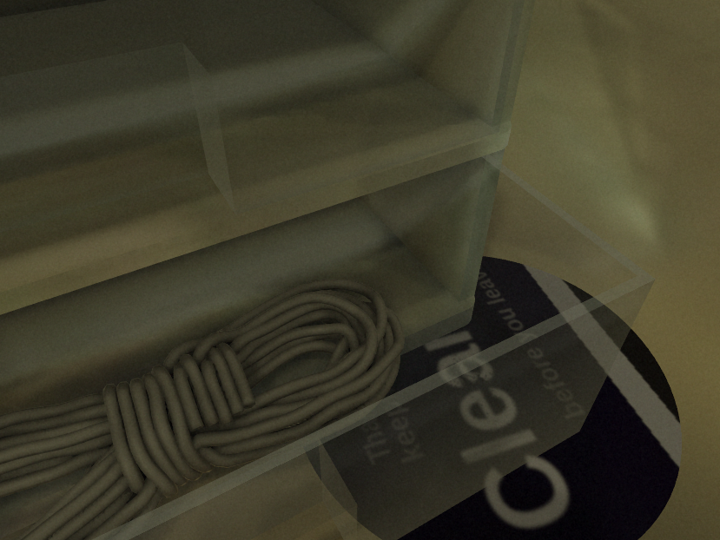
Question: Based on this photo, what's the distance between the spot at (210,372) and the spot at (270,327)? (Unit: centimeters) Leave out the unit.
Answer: 2.6

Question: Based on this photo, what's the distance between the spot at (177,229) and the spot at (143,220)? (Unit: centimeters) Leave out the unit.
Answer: 0.8

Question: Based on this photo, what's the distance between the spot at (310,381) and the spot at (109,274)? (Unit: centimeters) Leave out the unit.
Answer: 6.0

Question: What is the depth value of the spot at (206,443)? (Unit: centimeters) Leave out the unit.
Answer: 14.1

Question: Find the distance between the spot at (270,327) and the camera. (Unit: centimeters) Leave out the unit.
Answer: 17.0

